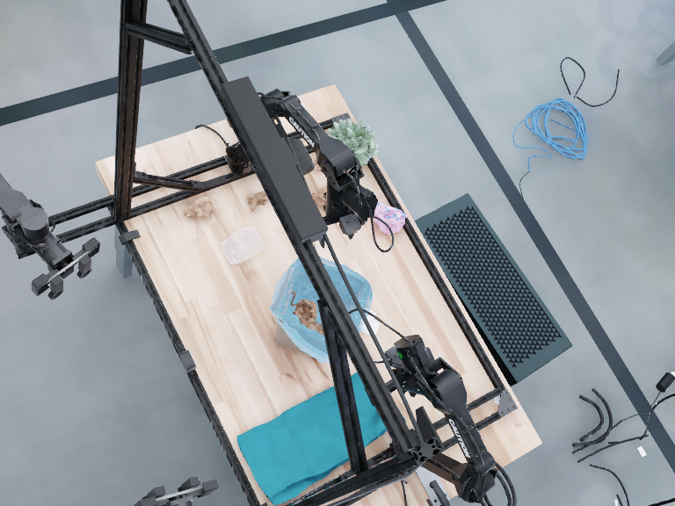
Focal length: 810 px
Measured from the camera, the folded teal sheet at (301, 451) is 2.02 m away.
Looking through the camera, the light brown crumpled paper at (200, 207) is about 2.20 m away.
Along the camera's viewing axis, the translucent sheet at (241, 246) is 2.20 m out.
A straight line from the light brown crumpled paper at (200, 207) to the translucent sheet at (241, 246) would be 0.15 m long.
